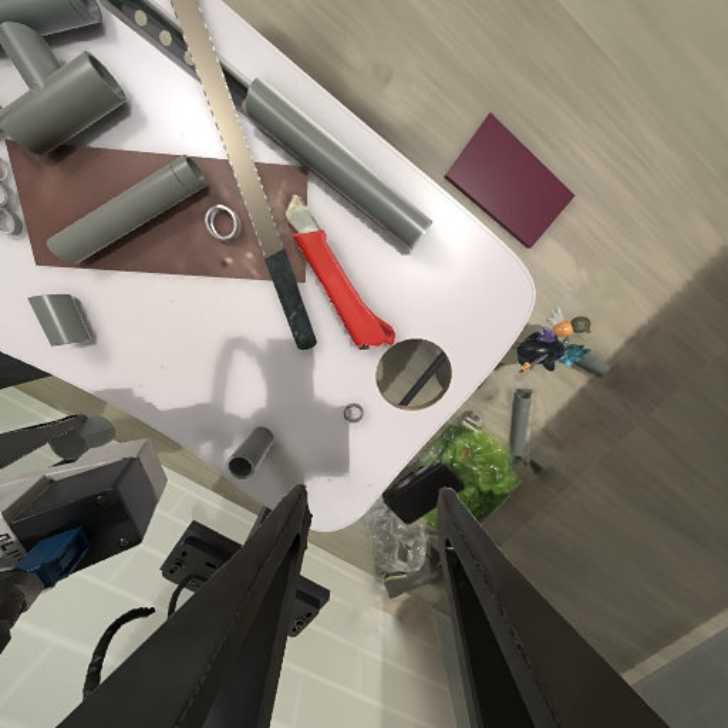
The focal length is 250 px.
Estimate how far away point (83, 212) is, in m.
0.220
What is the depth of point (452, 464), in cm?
52.2
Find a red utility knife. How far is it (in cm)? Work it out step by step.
Position in the image: (346, 293)
Edges: (285, 210), (380, 345)
Apparent size = sqrt((380 - 285)^2 + (345 - 210)^2) = 165 px
Physical size: about 13.8 cm
Distance from the camera = focal length * physical size / apparent size = 250 * 13.8 / 165 = 20.9 cm
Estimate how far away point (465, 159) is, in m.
0.399
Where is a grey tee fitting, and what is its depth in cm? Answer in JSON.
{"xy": [77, 98], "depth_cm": 18.0}
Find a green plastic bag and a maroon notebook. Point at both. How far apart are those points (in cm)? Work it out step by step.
Green plastic bag: pixel (494, 475), depth: about 51.5 cm
Maroon notebook: pixel (523, 188), depth: about 40.9 cm
Offset in the image plane: about 50.8 cm
Depth offset = 51.5 - 40.9 = 10.6 cm
Total distance = sqrt(offset in the image plane^2 + depth offset^2) = sqrt(50.8^2 + 10.6^2) = 51.9 cm
